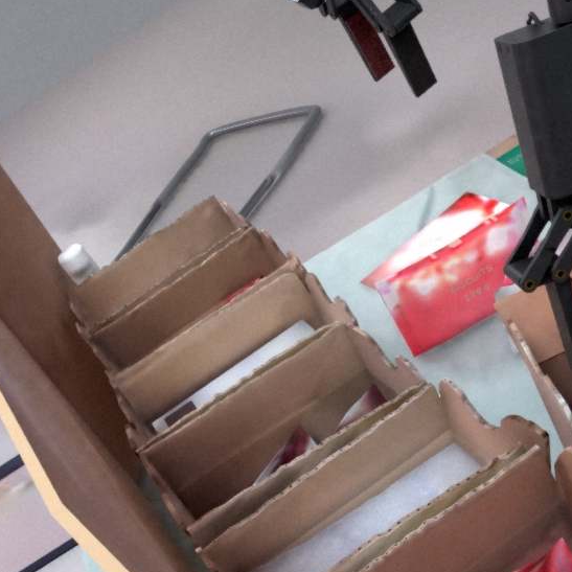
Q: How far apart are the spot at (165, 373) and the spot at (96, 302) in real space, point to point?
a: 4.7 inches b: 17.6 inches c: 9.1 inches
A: c: 9.1 inches
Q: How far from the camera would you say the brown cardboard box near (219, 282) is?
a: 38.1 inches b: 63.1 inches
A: a: 38.1 inches
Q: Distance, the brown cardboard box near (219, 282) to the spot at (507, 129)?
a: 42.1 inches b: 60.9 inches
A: b: 60.9 inches
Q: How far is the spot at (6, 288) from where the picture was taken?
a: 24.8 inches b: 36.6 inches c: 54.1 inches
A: b: 36.6 inches
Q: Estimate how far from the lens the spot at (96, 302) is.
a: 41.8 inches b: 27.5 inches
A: a: 41.8 inches
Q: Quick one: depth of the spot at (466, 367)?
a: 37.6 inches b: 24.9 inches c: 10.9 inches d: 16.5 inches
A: a: 37.6 inches
